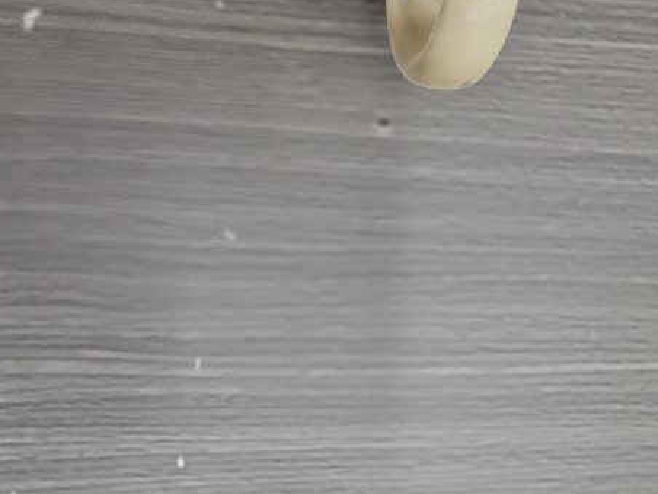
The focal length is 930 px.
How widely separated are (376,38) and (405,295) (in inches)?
2.89

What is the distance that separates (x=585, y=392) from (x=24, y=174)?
0.563 feet

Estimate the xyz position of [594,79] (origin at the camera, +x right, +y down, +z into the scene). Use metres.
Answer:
(0.080, -0.050, 0.277)

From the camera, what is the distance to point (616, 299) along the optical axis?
28.0cm

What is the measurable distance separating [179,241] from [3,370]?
56 millimetres

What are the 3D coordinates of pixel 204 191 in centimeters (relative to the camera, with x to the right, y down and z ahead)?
(-3.4, -1.5, 25.7)

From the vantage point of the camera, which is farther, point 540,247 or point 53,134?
point 540,247

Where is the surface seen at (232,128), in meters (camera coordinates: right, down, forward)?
(-0.026, -0.032, 0.258)

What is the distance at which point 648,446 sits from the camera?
28.3 centimetres

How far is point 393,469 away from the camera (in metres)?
0.268

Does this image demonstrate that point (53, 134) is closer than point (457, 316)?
Yes

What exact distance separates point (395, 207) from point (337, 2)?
60 mm

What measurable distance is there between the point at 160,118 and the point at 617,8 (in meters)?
0.140

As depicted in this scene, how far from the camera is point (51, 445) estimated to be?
251 mm

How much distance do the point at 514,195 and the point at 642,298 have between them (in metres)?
0.052

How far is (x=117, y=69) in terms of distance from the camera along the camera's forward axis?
9.95 inches

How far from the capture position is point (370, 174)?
266 millimetres

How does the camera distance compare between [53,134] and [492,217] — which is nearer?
[53,134]

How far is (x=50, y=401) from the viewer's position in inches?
9.89

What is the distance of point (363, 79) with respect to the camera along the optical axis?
26.5 centimetres

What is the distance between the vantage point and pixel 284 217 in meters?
0.261
